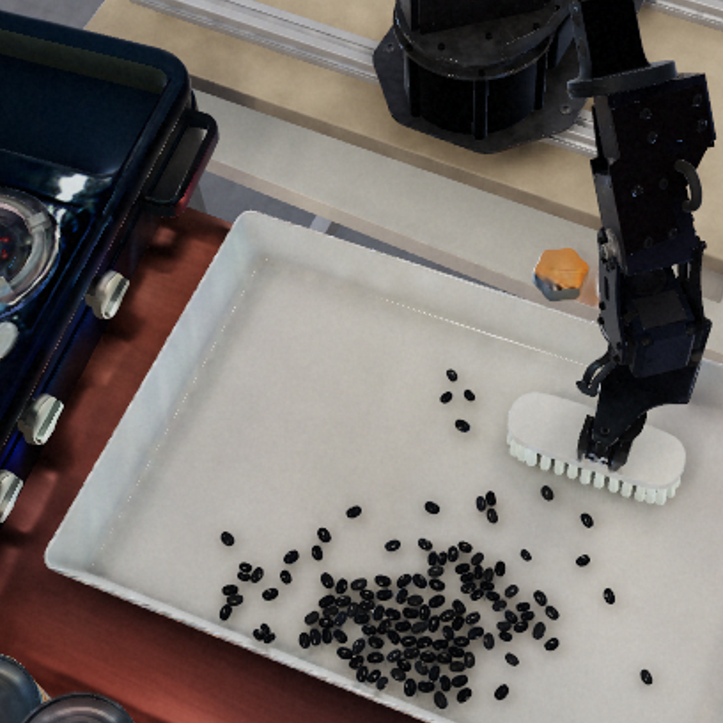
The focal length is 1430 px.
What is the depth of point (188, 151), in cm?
94.5
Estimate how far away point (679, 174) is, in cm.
64.0
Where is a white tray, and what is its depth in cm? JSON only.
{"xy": [236, 387], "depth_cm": 86.4}
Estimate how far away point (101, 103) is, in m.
0.944
